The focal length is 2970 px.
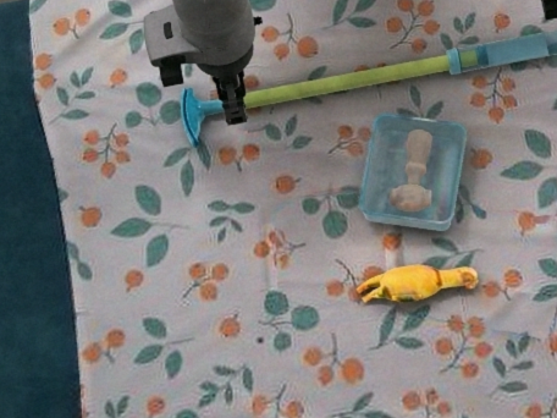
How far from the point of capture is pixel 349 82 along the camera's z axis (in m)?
3.72

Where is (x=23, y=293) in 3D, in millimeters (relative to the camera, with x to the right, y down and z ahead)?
(-314, 105, 3670)

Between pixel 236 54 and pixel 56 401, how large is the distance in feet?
1.57

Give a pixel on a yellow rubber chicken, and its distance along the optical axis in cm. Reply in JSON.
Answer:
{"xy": [401, 279], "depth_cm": 359.6}

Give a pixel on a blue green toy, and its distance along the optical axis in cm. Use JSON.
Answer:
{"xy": [498, 48], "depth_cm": 371.1}

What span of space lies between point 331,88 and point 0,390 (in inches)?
21.96

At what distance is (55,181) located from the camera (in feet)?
12.22

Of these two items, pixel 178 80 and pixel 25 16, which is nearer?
pixel 178 80

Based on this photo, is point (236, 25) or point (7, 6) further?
point (7, 6)

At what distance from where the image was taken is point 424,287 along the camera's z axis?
141.57 inches

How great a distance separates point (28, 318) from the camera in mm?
3657

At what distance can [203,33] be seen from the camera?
3473mm

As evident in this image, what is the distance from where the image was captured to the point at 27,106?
3769mm

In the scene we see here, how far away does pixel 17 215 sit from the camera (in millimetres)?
3712

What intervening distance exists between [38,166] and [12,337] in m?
0.23

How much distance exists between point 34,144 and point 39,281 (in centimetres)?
18.6

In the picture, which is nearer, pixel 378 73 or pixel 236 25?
pixel 236 25

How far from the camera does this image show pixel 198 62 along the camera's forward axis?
3.54 metres

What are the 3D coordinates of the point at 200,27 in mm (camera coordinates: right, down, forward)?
(-90, -210, 3452)
